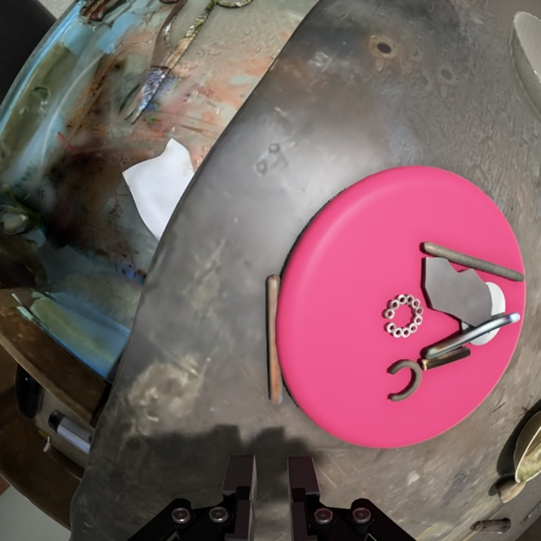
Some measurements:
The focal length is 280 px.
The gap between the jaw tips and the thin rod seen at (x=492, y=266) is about 11.5 centimetres.
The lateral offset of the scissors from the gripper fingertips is 8.8 centimetres left.
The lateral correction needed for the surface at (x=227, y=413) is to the left.
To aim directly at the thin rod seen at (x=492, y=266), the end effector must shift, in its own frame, up.
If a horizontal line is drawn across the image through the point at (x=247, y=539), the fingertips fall above it.
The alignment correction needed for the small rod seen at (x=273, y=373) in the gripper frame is 0.1 centimetres right and 2.9 centimetres up.
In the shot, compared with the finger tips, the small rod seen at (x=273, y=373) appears higher.
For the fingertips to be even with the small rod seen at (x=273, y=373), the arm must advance 1.9 centimetres.
